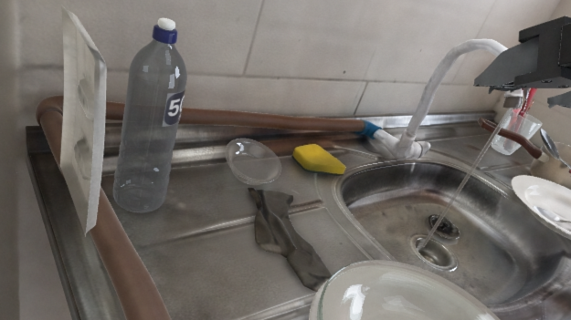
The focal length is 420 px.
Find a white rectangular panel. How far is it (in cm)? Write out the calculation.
Pixel: (85, 184)
Edges: (82, 228), (84, 28)
Apparent size = √((84 - 82)² + (228 - 28)²) = 200 px
True size ≈ 13.3 cm
Depth = focal length · true size / apparent size = 420 · 13.3 / 200 = 27.9 cm
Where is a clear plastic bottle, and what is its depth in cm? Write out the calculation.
Pixel: (147, 101)
Edges: (122, 122), (177, 130)
Apparent size = √((177 - 122)² + (130 - 122)²) = 56 px
True size ≈ 5.9 cm
Depth = focal length · true size / apparent size = 420 · 5.9 / 56 = 44.2 cm
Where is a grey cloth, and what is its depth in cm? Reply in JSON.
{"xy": [269, 236], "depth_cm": 53.5}
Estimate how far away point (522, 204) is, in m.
0.875
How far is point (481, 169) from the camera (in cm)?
96.6
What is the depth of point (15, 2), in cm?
45.3
